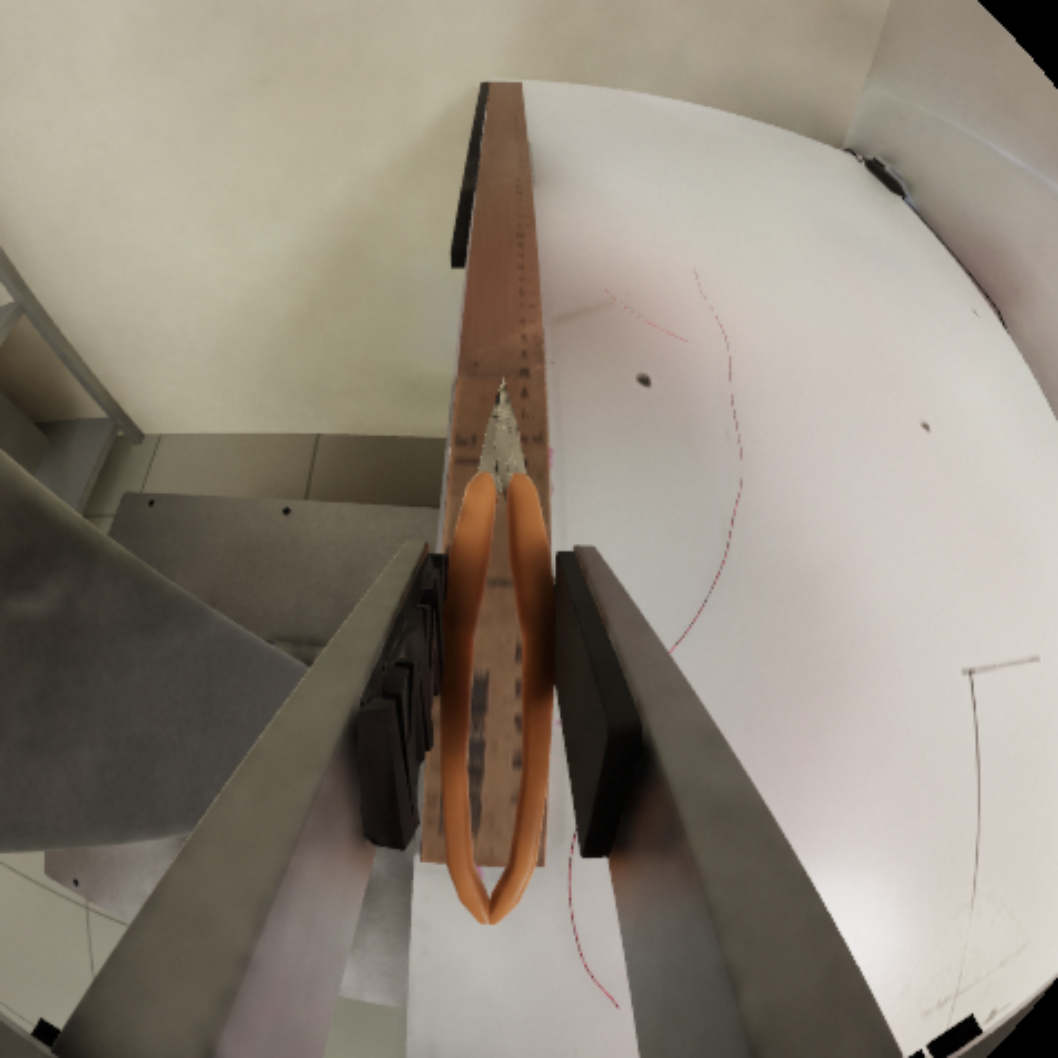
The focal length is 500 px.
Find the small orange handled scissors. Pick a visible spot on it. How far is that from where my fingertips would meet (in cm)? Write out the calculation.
Where the fingertips would meet: pixel (499, 599), depth ≈ 8.7 cm
Small orange handled scissors: pixel (518, 487), depth ≈ 9.2 cm
Ahead = object depth - fingertip depth = 9.2 - 8.7 = 0.5 cm
Right of the fingertips ≈ 0.4 cm
Down from the fingertips ≈ -2.0 cm
Distance = sqrt(ahead^2 + right^2 + down^2) = sqrt(0.5^2 + 0.4^2 + (-2.0)^2) = 2.1 cm
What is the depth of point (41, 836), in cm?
12.0
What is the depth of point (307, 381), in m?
0.93
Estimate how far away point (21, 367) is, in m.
0.86
